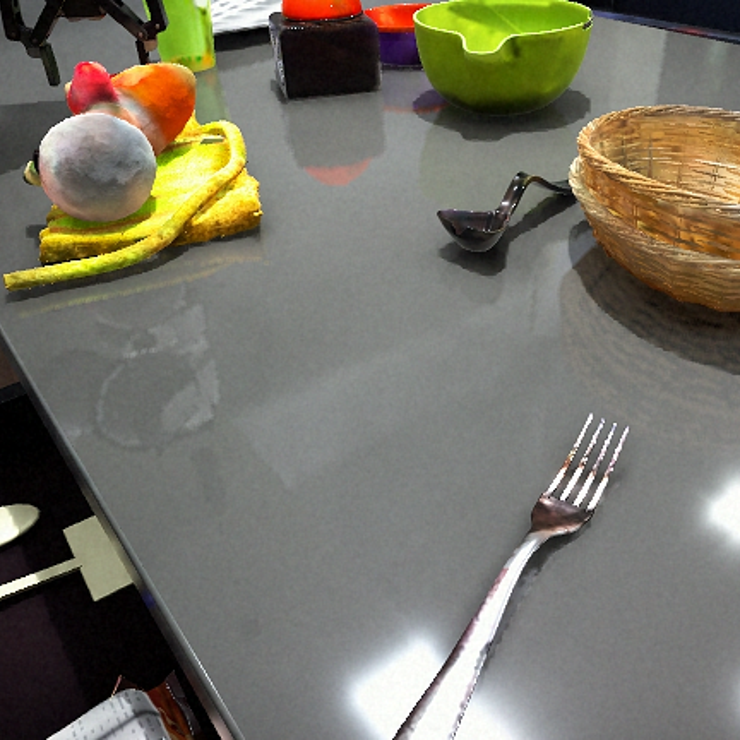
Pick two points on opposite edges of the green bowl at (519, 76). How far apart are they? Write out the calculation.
Actual size ≈ 16.7 cm
Opposite edges: (420, 58), (584, 58)
Apparent size = 584 − 420 = 164 px
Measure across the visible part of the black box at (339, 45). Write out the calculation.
Actual size ≈ 12.1 cm
Opposite edges: (272, 52), (378, 42)
Apparent size = √((378 − 272)² + (52 − 42)²) = 106 px
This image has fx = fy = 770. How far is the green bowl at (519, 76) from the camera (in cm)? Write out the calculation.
Distance from the camera = focal length × actual size / apparent size = 770 × 16.7 / 164 = 78.4 cm
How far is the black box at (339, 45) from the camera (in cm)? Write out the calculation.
Distance from the camera = focal length × actual size / apparent size = 770 × 12.1 / 106 = 87.9 cm
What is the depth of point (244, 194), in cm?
59.6
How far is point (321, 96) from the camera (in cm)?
87.8
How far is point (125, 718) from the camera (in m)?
0.352
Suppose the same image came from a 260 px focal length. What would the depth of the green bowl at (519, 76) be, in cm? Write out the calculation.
Distance from the camera = focal length × actual size / apparent size = 260 × 16.7 / 164 = 26.5 cm
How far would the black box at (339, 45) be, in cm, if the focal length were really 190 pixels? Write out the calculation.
Distance from the camera = focal length × actual size / apparent size = 190 × 12.1 / 106 = 21.7 cm
